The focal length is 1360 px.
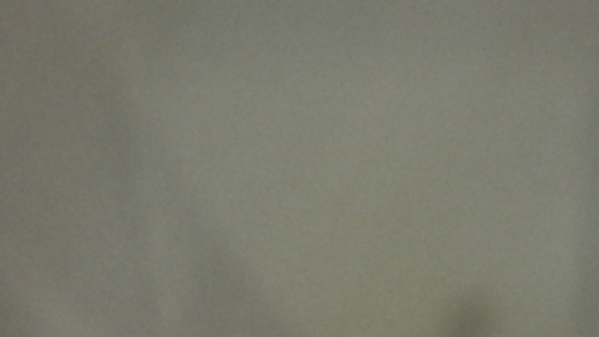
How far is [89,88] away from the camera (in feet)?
0.319

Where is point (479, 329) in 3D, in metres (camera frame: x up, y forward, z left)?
(-0.012, 0.102, -0.014)

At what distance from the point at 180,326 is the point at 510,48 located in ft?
0.106

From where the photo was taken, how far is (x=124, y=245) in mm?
101

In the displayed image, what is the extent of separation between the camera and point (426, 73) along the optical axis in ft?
0.313

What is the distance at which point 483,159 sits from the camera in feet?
0.319

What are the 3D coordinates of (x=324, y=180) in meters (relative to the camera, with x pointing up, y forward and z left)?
(-0.001, 0.099, -0.002)

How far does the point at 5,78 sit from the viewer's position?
9.7cm

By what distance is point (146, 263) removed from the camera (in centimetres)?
10.2

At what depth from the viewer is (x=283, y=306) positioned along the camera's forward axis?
0.102m

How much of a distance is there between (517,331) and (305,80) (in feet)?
0.082

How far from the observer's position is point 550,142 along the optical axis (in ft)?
0.317

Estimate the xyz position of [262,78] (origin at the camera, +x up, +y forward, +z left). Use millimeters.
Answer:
(6, 96, 3)

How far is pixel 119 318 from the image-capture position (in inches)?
4.07
